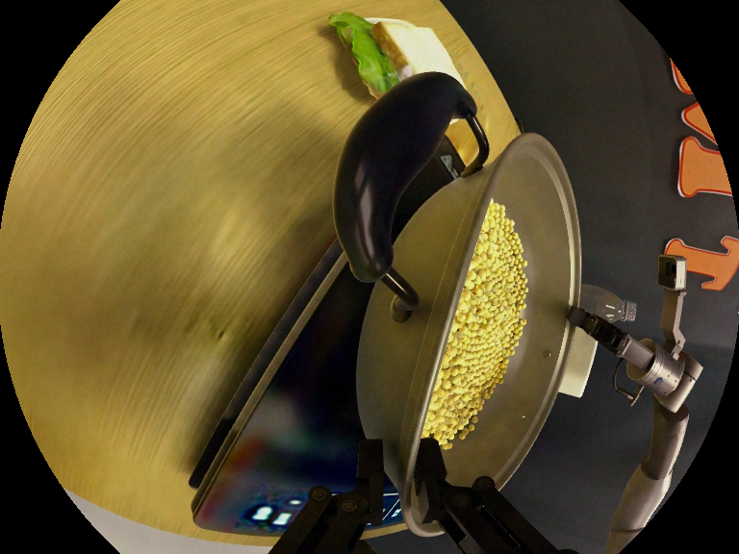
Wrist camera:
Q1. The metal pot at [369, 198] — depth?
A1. roughly 5 centimetres

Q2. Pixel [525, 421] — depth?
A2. roughly 21 centimetres

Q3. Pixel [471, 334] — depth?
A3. roughly 20 centimetres

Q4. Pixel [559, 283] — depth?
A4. roughly 23 centimetres

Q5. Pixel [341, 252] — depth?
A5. roughly 17 centimetres

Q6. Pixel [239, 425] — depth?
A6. roughly 11 centimetres

